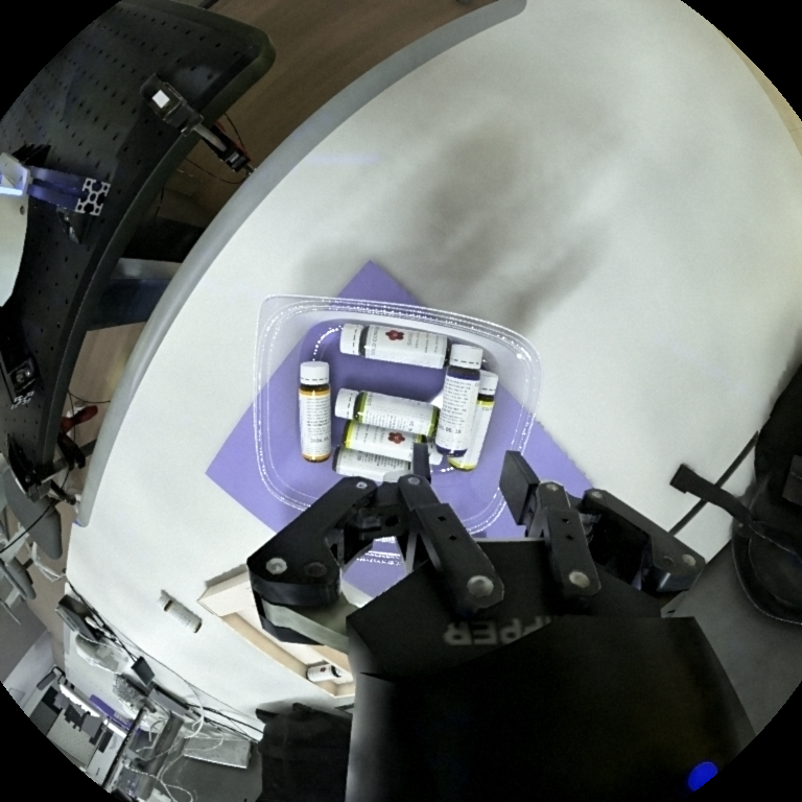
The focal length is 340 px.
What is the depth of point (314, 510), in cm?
9.6
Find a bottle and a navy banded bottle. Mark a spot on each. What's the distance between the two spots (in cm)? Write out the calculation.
Bottle: pixel (402, 407), depth ≈ 24.5 cm
Navy banded bottle: pixel (462, 402), depth ≈ 22.3 cm
Gap in the image plane ≈ 4.0 cm
Depth gap = 24.5 - 22.3 = 2.2 cm
Distance = √(gap in the image plane² + depth gap²) = √(4.0² + 2.2²) = 4.6 cm
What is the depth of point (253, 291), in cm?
24.8
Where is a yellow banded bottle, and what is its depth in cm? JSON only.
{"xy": [400, 441], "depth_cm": 25.1}
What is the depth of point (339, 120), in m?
0.204
